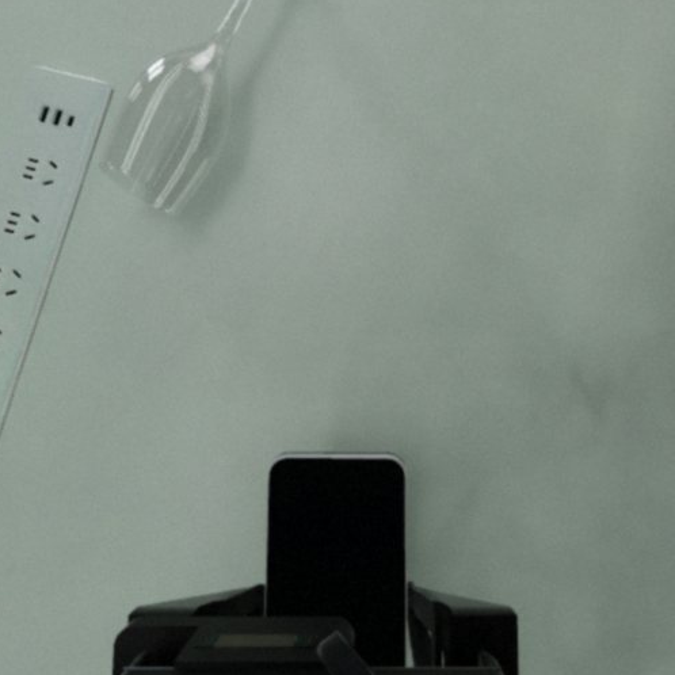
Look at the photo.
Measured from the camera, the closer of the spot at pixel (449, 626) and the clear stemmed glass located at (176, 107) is the spot at pixel (449, 626).
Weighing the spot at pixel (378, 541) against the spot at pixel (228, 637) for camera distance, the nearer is the spot at pixel (228, 637).
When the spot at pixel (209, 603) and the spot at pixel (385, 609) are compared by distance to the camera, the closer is the spot at pixel (209, 603).
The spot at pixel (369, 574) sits 6.4in from the camera.
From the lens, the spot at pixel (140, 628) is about 4.0in away.
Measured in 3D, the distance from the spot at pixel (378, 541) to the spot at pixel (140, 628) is 4.1in.
